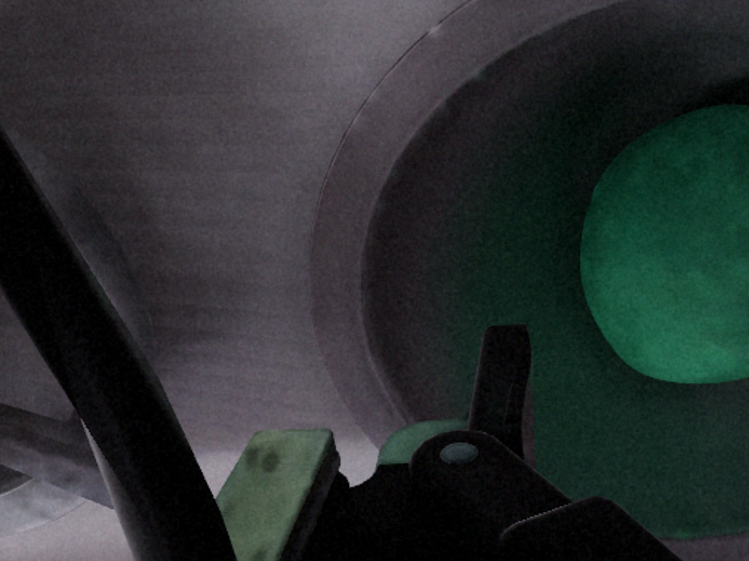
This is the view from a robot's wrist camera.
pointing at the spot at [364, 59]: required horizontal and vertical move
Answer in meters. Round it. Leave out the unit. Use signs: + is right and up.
(-0.07, 0.04)
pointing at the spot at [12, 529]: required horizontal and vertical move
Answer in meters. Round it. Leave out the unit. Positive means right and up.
(-0.17, -0.08)
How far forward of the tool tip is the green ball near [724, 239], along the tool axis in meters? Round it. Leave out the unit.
0.05
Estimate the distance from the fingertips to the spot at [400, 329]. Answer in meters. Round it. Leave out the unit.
0.10
